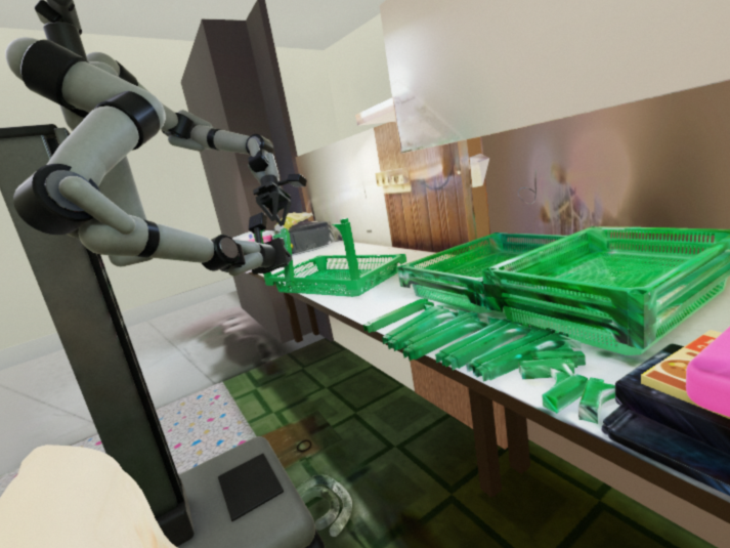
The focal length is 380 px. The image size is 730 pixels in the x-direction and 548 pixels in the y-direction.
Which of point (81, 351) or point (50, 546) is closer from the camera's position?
point (50, 546)

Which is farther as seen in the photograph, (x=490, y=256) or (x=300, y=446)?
(x=300, y=446)

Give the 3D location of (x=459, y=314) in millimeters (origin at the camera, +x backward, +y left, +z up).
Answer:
(-742, -184, -80)

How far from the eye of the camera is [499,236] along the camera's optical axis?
3.601 ft

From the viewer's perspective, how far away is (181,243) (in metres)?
0.68

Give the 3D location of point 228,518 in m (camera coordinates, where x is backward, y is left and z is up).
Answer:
(-1.020, 0.367, -0.659)

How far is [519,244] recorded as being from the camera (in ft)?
3.44

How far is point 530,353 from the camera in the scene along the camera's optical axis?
1.839ft

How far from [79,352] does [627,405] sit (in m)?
1.00

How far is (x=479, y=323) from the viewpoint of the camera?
690 millimetres

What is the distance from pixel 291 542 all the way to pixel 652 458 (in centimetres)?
89.3

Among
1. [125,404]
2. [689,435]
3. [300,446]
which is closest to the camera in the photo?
[689,435]

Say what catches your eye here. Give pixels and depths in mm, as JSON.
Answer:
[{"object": "green bar", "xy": [490, 355], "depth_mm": 574}]

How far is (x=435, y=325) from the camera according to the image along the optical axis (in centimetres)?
75.1

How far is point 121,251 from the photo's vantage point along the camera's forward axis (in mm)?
592

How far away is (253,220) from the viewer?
3.047 feet

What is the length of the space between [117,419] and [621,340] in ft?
3.37

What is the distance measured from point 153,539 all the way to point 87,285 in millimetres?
662
